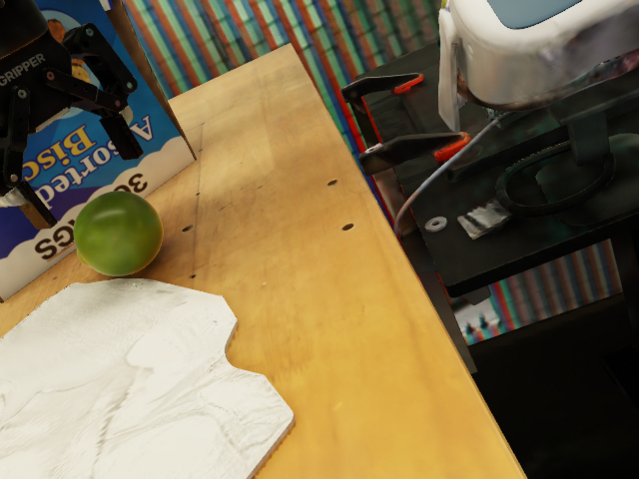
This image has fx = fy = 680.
<question>Is point 46,192 at less than 40 cm from the camera? (yes/no)</question>
<answer>No.</answer>
<question>What's the camera-distance offset of point 72,243 beyond point 156,395?</question>
<answer>26.4 cm.</answer>
<question>how far away is point 527,141 from the camera in this shot</question>
<answer>62.0 cm.</answer>
<question>what depth is the green pear near 102,233 at</question>
<answer>50.1 cm.</answer>
<question>Estimate the camera's range to point 16,343.</question>
<answer>50.9 cm.</answer>
<question>Camera distance of point 294,322?</question>
<answer>39.0 cm.</answer>
<question>Give the 3D distance separating point 607,12 and the green pear near 102,233.</question>
<answer>36.4 cm.</answer>
<question>Depth reading at point 607,12?</question>
<answer>38.6 cm.</answer>
